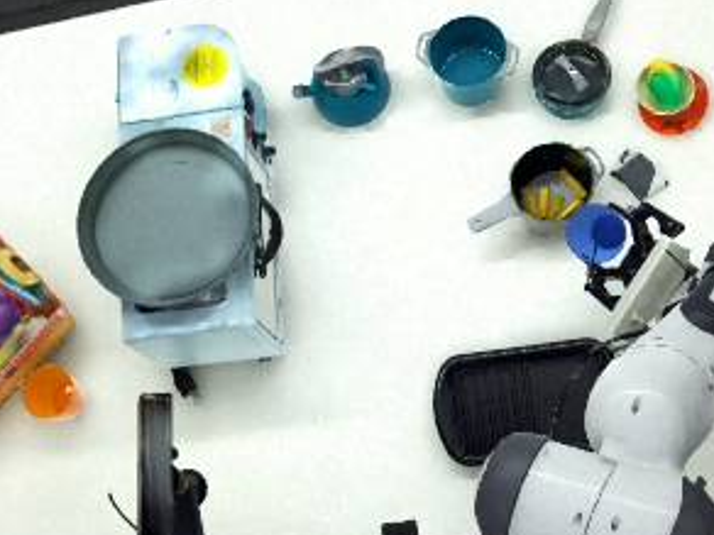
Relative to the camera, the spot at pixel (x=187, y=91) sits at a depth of 1.77 metres.
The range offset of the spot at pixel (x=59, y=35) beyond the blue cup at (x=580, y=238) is 0.35 metres.
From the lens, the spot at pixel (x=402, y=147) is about 1.91 metres away.
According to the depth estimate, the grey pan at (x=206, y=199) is 1.72 metres from the camera.
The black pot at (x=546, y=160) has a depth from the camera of 1.84 metres.
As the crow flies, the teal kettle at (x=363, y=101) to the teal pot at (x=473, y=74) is 0.18 metres.
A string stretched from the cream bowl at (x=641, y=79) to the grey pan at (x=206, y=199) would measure 0.65 metres.
